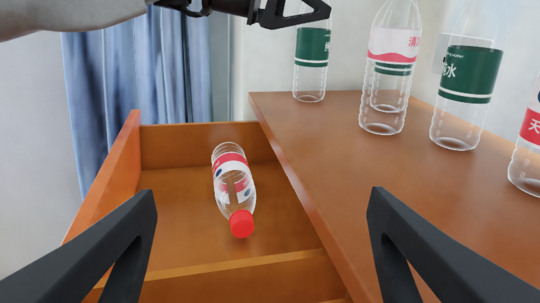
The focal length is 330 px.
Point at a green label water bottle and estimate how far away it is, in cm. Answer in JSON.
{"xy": [477, 83], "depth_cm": 40.5}
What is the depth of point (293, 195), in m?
0.576
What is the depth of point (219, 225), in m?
0.489
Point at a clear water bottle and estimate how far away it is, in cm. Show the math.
Location: (395, 55)
Edge pixels: (367, 59), (413, 68)
Apparent size = sqrt((413 - 367)**2 + (68 - 59)**2) = 47 px
Real size ~ 6.3 cm
Depth = focal length * real size / apparent size = 330 * 6.3 / 47 = 44.2 cm
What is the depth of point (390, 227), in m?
0.094
